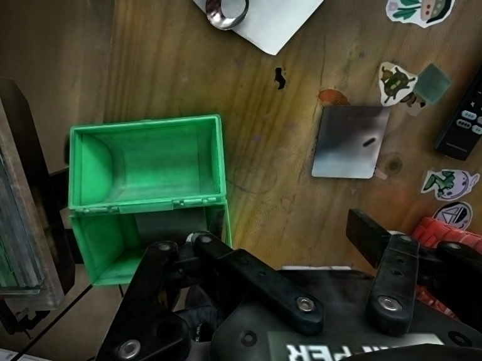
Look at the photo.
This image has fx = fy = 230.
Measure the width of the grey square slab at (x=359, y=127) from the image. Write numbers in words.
sixty-seven millimetres
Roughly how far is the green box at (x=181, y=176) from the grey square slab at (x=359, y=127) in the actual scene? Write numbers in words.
one hundred ninety-three millimetres
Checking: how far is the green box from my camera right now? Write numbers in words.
two hundred thirty-eight millimetres
